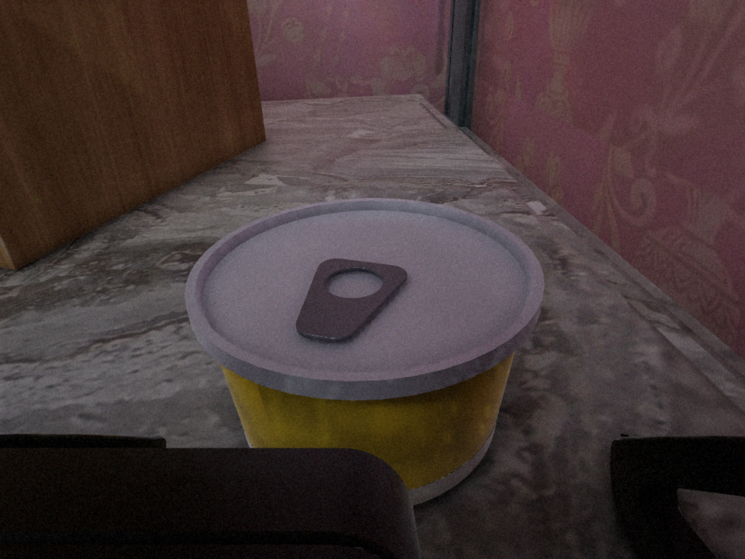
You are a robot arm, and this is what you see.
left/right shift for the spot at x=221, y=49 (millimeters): left by 95
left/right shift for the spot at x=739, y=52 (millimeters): right by 148
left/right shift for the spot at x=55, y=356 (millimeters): left by 100
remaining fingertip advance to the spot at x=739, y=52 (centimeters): 10.1
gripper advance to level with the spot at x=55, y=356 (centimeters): 4.6
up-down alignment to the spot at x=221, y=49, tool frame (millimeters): up by 168
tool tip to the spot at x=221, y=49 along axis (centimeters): 20.1
